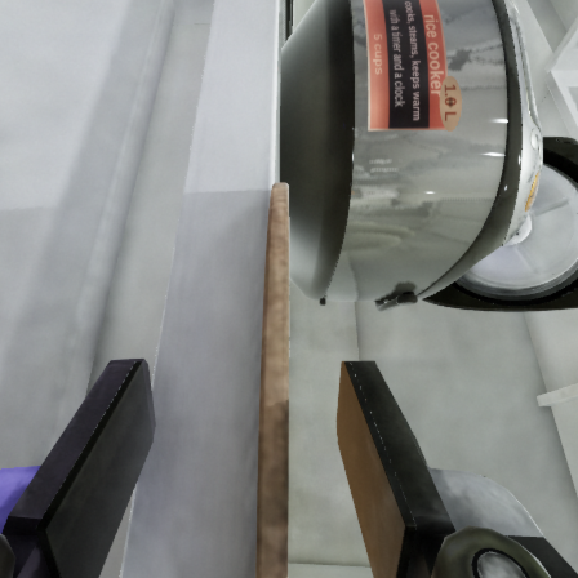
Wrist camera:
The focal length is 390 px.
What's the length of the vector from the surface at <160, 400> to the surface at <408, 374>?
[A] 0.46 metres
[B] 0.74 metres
[B] 0.74 metres

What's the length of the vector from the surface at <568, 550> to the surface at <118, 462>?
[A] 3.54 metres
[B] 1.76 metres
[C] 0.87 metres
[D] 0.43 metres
[C] 0.87 metres

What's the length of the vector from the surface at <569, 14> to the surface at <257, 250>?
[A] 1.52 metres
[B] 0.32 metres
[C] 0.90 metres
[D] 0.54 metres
[C] 0.90 metres

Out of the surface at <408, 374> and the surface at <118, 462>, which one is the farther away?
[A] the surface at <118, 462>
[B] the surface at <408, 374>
[B] the surface at <408, 374>

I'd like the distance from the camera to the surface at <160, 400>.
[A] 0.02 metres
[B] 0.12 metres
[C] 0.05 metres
[B] 0.12 metres

